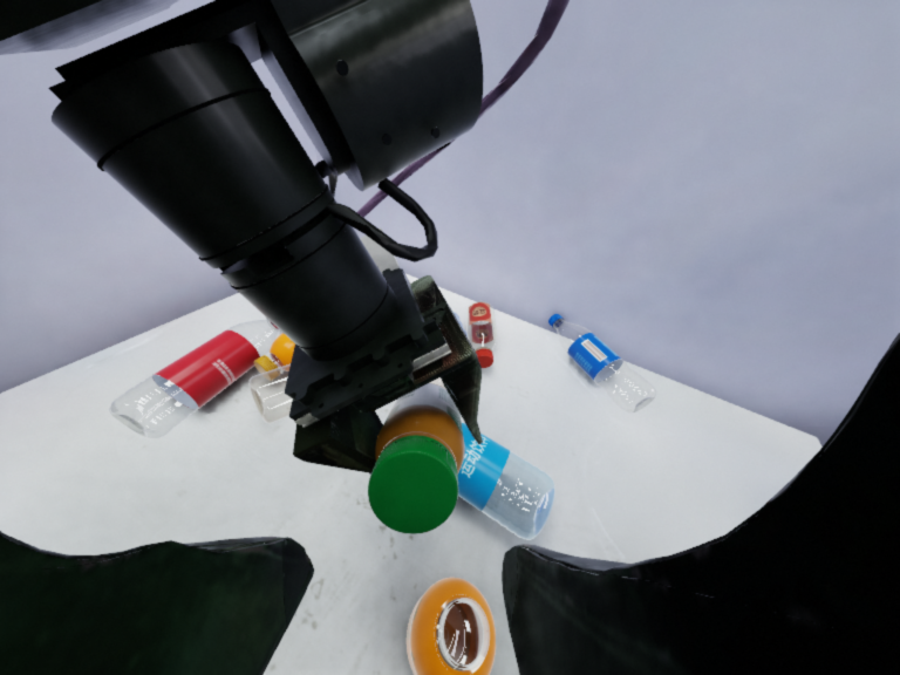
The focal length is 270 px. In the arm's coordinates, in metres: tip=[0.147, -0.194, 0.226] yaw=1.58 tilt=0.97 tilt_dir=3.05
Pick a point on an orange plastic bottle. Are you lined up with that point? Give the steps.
Orange plastic bottle: at (459, 645)
Where the gripper would land, going straight down: (395, 606)
Gap right in the picture ≈ 0.061 m
Gap up in the picture ≈ -0.025 m
Picture right, in the arm's axes = (cos(yaw), sin(yaw)) = (cos(1.58), sin(1.58)) = (-0.009, 1.000)
Picture up, in the arm's axes = (-sin(yaw), cos(yaw)) = (-1.000, -0.009)
Move = gap right · picture right + gap up · picture up = 0.061 · (-0.009, 1.000) + (-0.025) · (-1.000, -0.009) = (0.024, 0.061) m
Goal = tip + move = (0.147, -0.194) + (0.024, 0.061) = (0.171, -0.133) m
Distance to move = √(0.024² + 0.061²) = 0.066 m
Lined up (within 0.02 m)? 0.066 ≥ 0.02, so no
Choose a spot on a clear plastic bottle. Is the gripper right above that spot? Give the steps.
Clear plastic bottle: at (157, 395)
Where the gripper would land, going straight down: (395, 606)
Gap right in the picture ≈ -0.298 m
Gap up in the picture ≈ 0.168 m
Picture right, in the arm's axes = (cos(yaw), sin(yaw)) = (cos(1.58), sin(1.58)) = (-0.009, 1.000)
Picture up, in the arm's axes = (-sin(yaw), cos(yaw)) = (-1.000, -0.009)
Move = gap right · picture right + gap up · picture up = -0.298 · (-0.009, 1.000) + 0.168 · (-1.000, -0.009) = (-0.165, -0.300) m
Goal = tip + move = (0.147, -0.194) + (-0.165, -0.300) = (-0.018, -0.494) m
Distance to move = √((-0.165)² + (-0.300)²) = 0.342 m
Lined up (within 0.02 m)? 0.342 ≥ 0.02, so no
